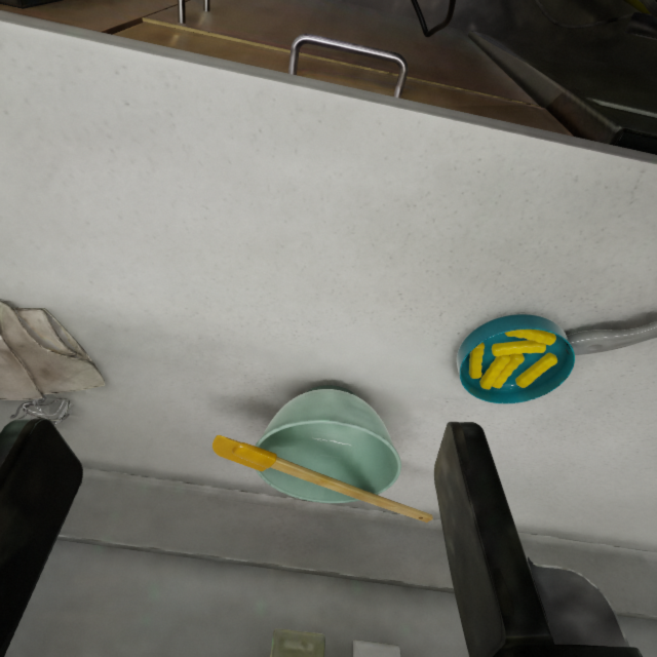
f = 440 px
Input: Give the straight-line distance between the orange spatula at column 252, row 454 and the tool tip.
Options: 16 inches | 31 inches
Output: 16 inches
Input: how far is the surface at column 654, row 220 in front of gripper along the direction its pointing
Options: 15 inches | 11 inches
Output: 11 inches
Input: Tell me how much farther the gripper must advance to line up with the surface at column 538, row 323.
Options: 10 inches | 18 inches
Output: 10 inches
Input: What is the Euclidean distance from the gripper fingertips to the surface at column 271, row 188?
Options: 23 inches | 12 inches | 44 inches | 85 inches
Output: 12 inches
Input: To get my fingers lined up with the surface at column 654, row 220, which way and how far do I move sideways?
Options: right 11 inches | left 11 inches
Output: right 11 inches
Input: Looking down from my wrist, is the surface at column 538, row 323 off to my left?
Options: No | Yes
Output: No
